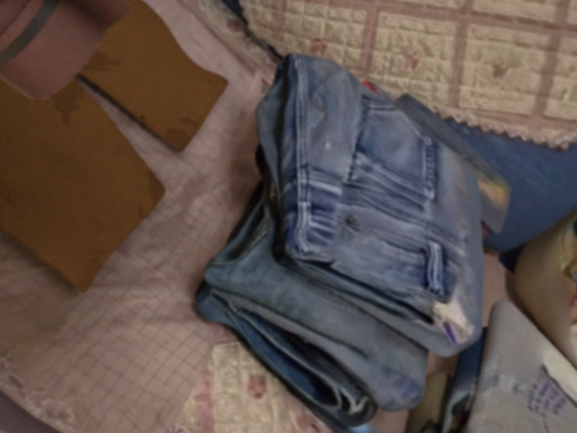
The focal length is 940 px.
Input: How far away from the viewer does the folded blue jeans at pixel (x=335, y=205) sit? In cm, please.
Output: That's 92.8 cm.
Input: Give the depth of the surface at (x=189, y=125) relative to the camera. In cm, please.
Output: 111.8 cm, roughly.
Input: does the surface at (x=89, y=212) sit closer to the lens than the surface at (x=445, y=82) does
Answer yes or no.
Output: yes
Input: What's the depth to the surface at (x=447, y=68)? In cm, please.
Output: Looks like 123.5 cm.
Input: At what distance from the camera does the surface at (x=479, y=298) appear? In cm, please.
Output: Maybe 100.4 cm.
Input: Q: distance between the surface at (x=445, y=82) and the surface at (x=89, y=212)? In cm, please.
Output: roughly 53.4 cm
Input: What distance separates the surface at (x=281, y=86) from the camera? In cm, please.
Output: Approximately 101.2 cm.
